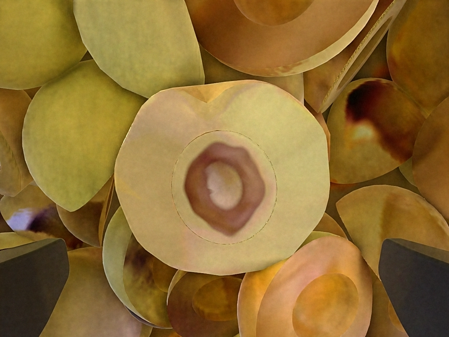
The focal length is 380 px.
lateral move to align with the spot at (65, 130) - 2 in left.
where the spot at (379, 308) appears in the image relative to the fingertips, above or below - Below.
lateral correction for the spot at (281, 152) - Right.
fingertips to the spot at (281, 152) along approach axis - 1 in.
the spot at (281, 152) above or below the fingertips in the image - Above.
